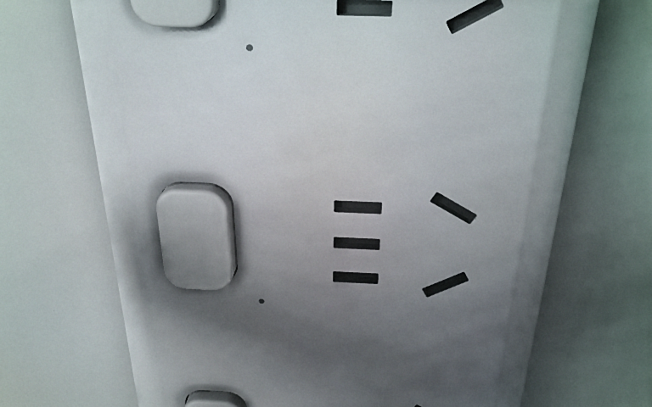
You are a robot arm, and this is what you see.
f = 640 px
depth from camera for the point at (227, 366)
I need it in inches. -> 4.4 inches or so.
Measure the point at (426, 0) to the point at (412, 54), straight line. I need it in inches. -> Roughly 0.3 inches in a straight line.
Please verify whether the lens is less than 3 inches from the point at (257, 320). -> nope
So how far is the point at (227, 366) from the point at (498, 398), in inches? -> It comes to 1.9 inches.
Depth difference? the point at (263, 349) vs. the point at (412, 54). I need it in inches. -> Approximately 1.0 inches.
Length of the straight line joining the point at (263, 349) and the point at (466, 244), in inches? -> 1.6 inches
depth from camera for the point at (498, 398)
I need it in inches. -> Somewhere near 4.4 inches.
